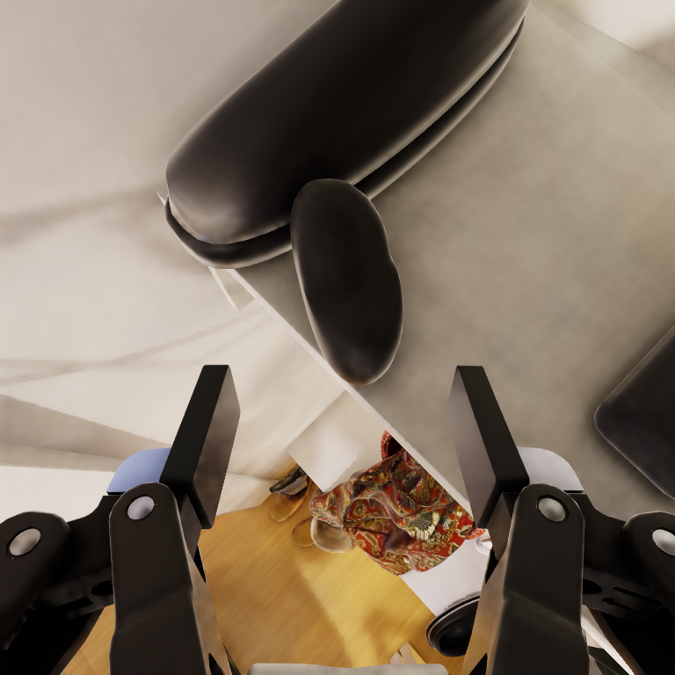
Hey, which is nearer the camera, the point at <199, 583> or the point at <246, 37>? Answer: The point at <199, 583>
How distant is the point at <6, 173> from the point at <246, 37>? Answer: 5.3 inches
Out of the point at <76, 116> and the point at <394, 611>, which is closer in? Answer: The point at <76, 116>
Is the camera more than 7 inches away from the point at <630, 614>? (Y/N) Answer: N
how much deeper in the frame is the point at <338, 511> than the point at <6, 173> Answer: 34.5 inches
